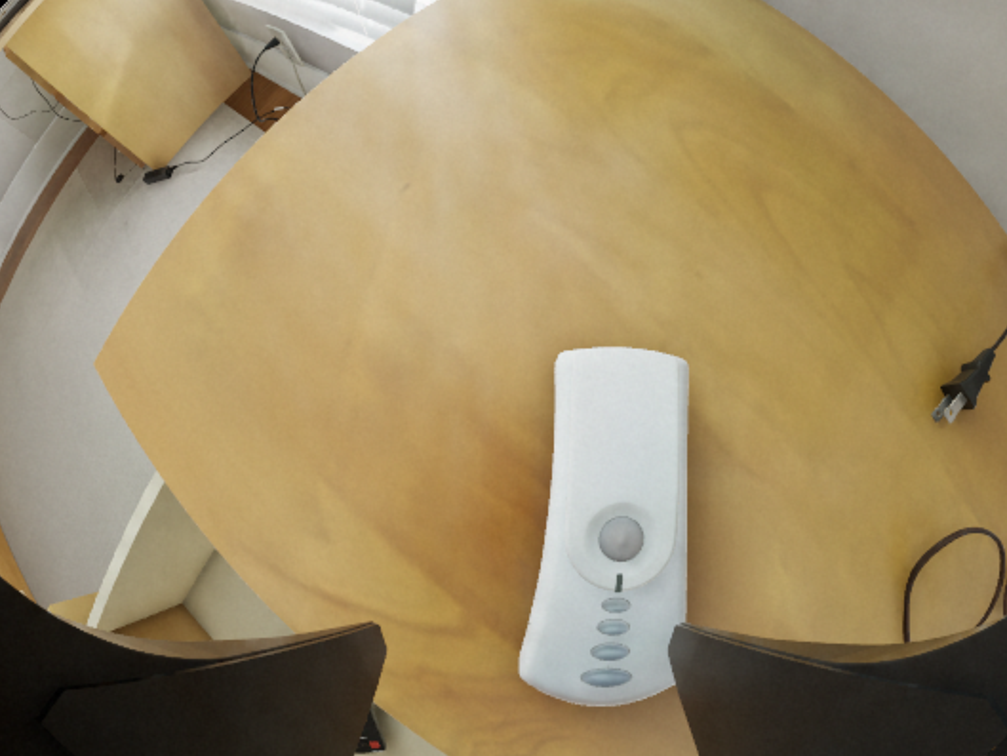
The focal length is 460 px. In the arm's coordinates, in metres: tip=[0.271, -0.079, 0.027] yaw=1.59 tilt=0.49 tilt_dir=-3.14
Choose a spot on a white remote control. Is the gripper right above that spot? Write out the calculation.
White remote control: at (632, 490)
Spot straight below the gripper: (527, 574)
Offset right in the picture: about 0.034 m
Offset up in the picture: about 0.035 m
Picture right, in the arm's axes = (cos(yaw), sin(yaw)) = (cos(1.59), sin(1.59)) = (-0.019, 1.000)
Picture up, in the arm's axes = (-sin(yaw), cos(yaw)) = (-1.000, -0.019)
Move = offset right * picture right + offset up * picture up = 0.034 * (-0.019, 1.000) + 0.035 * (-1.000, -0.019) = (-0.036, 0.033) m
New position = tip + move = (0.271, -0.079) + (-0.036, 0.033) = (0.235, -0.046) m
Length of the move = sqrt((-0.036)^2 + 0.033^2) = 0.049 m
Lined up (within 0.02 m)? 0.049 >= 0.02, so no
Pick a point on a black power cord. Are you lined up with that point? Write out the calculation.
Black power cord: at (969, 389)
Spot straight below the gripper: (527, 574)
Offset right in the picture: about 0.225 m
Offset up in the picture: about 0.073 m
Picture right, in the arm's axes = (cos(yaw), sin(yaw)) = (cos(1.59), sin(1.59)) = (-0.019, 1.000)
Picture up, in the arm's axes = (-sin(yaw), cos(yaw)) = (-1.000, -0.019)
Move = offset right * picture right + offset up * picture up = 0.225 * (-0.019, 1.000) + 0.073 * (-1.000, -0.019) = (-0.077, 0.224) m
New position = tip + move = (0.271, -0.079) + (-0.077, 0.224) = (0.194, 0.145) m
Length of the move = sqrt((-0.077)^2 + 0.224^2) = 0.237 m
Lined up (within 0.02 m)? 0.237 >= 0.02, so no
